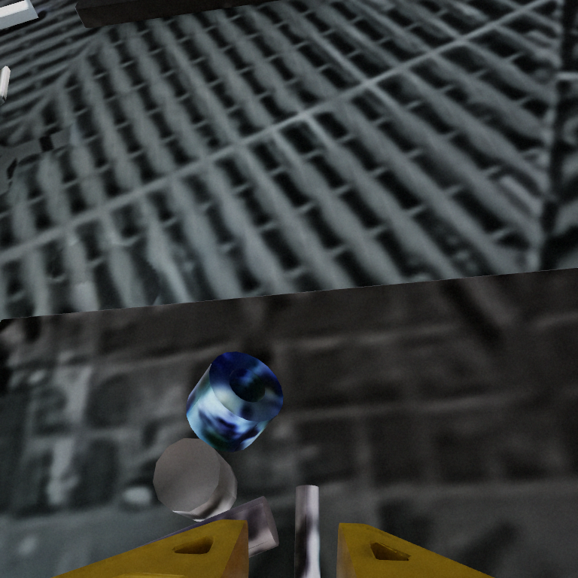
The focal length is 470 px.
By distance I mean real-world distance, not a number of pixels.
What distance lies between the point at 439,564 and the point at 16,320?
129mm

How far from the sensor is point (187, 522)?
102mm

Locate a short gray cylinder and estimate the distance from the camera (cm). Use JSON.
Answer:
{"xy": [205, 491], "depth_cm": 9.0}

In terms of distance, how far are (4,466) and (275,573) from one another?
0.072 m

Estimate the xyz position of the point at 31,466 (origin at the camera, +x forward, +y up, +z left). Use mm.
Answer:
(115, -43, 63)

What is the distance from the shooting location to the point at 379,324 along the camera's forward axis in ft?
0.393

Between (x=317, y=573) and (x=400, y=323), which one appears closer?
(x=317, y=573)

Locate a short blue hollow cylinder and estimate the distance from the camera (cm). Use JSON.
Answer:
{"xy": [217, 404], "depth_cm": 9.4}

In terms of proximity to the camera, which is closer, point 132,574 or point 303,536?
point 132,574

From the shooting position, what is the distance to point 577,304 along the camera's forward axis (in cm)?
11.4

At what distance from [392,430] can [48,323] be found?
101 mm

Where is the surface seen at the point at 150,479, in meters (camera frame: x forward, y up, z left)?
(0.108, -0.044, 0.032)

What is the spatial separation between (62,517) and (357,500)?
6.7 centimetres

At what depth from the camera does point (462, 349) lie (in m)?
0.113

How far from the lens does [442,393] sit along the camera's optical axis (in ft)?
0.354

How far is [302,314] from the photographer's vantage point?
0.125 m

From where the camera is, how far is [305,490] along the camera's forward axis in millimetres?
97

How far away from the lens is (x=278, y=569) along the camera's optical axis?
95 millimetres
